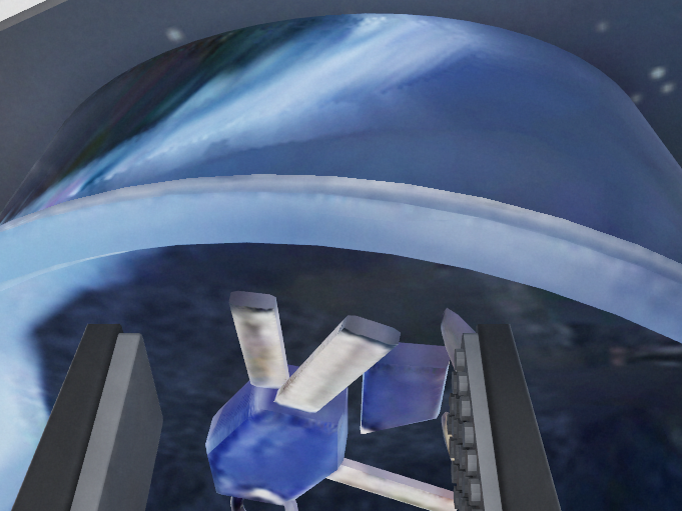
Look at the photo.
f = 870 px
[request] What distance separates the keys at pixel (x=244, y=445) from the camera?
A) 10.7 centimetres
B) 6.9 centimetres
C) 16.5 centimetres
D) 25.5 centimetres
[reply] C
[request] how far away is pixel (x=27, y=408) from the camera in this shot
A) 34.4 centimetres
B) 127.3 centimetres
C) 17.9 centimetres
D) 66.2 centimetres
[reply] C
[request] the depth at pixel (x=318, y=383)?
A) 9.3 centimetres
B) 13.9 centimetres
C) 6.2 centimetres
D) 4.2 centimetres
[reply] B
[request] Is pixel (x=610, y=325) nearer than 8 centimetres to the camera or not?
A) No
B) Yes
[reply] A
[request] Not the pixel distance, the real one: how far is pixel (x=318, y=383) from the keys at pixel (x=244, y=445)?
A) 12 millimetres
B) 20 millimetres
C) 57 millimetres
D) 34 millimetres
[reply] D
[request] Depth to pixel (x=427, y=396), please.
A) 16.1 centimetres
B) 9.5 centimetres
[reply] A
